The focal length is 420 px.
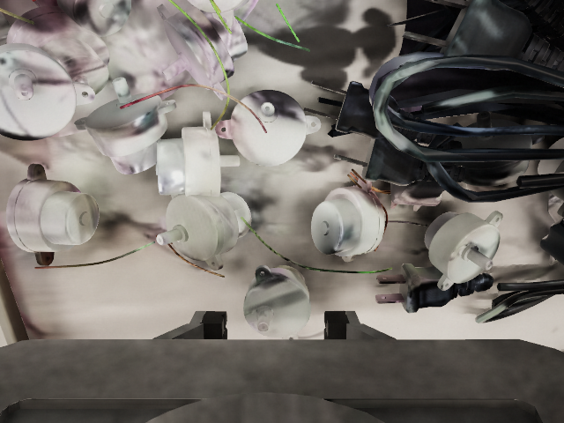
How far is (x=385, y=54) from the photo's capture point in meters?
0.202

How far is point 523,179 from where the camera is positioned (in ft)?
0.521

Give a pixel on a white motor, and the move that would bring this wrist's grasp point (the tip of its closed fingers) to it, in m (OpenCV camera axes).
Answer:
[275, 304], offset (0.000, -0.008, 0.006)

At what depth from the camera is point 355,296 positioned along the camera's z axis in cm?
24.5

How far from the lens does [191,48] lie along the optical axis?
0.167 m

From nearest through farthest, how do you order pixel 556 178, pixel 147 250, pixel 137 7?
pixel 556 178 < pixel 137 7 < pixel 147 250

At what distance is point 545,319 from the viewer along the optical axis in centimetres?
25.0

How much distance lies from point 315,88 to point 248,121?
0.044 metres

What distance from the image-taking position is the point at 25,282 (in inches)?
9.49

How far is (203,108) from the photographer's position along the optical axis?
0.210 metres

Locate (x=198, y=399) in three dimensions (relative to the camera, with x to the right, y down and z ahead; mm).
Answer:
(-23, 53, 119)

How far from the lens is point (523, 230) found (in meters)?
0.232

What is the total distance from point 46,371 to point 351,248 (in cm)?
13.5

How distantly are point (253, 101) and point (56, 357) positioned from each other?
122 mm

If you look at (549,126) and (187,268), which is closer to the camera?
(549,126)

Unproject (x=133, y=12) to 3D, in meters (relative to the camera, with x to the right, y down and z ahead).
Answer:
(-0.064, -0.086, 0.183)

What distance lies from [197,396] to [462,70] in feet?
0.549

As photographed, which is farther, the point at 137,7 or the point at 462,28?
the point at 137,7
